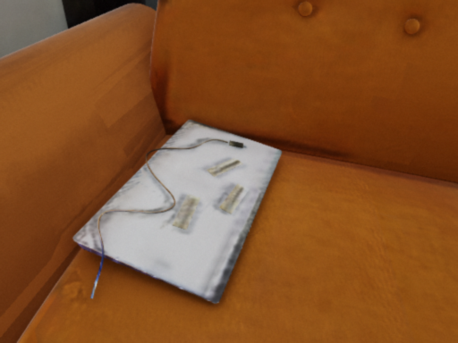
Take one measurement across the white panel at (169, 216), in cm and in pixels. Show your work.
Actual span ≈ 18.0 cm
Edge pixels: (115, 194), (242, 247)
Span in pixels = sqrt((242 - 115)^2 + (247 - 194)^2) = 138 px
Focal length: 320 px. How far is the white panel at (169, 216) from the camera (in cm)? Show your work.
Distance = focal length * actual span / span in pixels = 320 * 18.0 / 138 = 41.7 cm
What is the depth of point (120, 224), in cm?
38.2
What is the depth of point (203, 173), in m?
0.475
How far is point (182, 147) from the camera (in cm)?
51.5
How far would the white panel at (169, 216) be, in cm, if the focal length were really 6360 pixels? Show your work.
Distance = focal length * actual span / span in pixels = 6360 * 18.0 / 138 = 829.6 cm
